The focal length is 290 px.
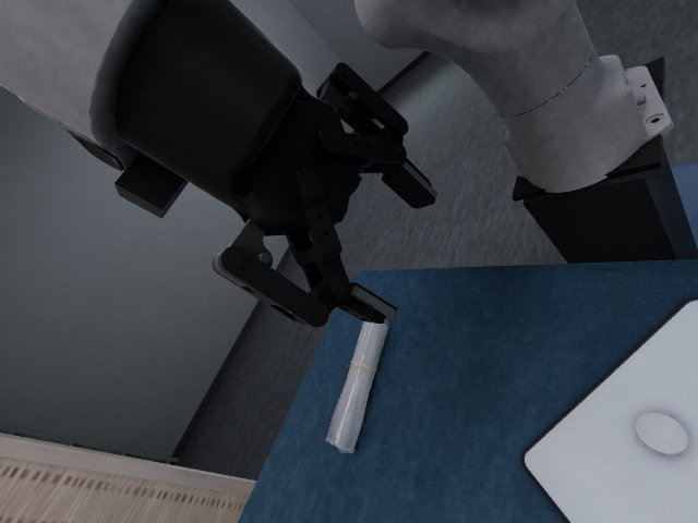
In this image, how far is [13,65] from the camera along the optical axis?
8.9 centimetres

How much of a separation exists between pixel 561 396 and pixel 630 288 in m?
0.137

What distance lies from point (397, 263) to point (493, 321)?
152.2cm

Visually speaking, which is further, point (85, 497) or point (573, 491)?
point (85, 497)

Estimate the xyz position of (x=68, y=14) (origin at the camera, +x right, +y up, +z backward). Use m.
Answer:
(-0.080, 0.070, -0.081)

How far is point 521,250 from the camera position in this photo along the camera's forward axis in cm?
126.8

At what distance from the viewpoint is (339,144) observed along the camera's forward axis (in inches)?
5.85

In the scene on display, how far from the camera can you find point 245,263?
0.125 metres

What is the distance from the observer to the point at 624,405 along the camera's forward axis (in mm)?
259

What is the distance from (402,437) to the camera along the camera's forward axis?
409mm

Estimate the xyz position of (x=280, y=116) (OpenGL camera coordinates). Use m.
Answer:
(-0.028, 0.059, -0.116)

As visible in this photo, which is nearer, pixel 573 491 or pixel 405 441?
pixel 573 491

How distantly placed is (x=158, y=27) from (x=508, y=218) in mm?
1578

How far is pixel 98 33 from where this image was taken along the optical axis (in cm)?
8.4

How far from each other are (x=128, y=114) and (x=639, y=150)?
525 millimetres

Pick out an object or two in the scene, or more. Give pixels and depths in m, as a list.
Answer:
- white disc (663, 439): 0.225 m
- plastic-wrapped roll (362, 356): 0.502 m

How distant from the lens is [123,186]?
15.5 cm

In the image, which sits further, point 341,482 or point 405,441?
point 341,482
